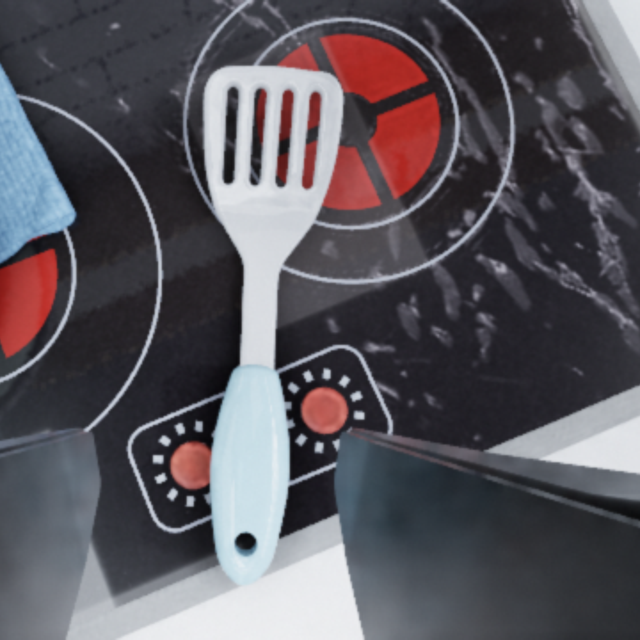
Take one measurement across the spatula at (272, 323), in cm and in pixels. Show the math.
Actual size ≈ 12.2 cm
Endpoints: (272, 66), (272, 557)
Apparent size = 557 - 66 = 491 px
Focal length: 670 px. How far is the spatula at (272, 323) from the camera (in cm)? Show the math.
Depth = focal length * actual size / apparent size = 670 * 12.2 / 491 = 16.6 cm
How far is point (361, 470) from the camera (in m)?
0.080
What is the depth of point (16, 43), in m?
0.191
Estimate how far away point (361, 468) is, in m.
0.080
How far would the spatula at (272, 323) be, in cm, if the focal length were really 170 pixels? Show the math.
Depth = focal length * actual size / apparent size = 170 * 12.2 / 491 = 4.2 cm
